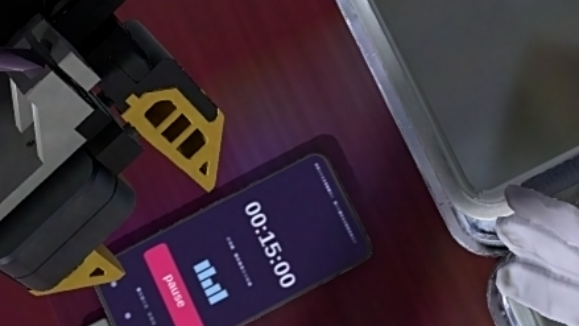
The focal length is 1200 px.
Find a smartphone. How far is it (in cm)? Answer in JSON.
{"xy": [311, 243], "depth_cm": 73.4}
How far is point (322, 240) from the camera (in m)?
0.73
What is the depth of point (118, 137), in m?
0.35
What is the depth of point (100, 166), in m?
0.35
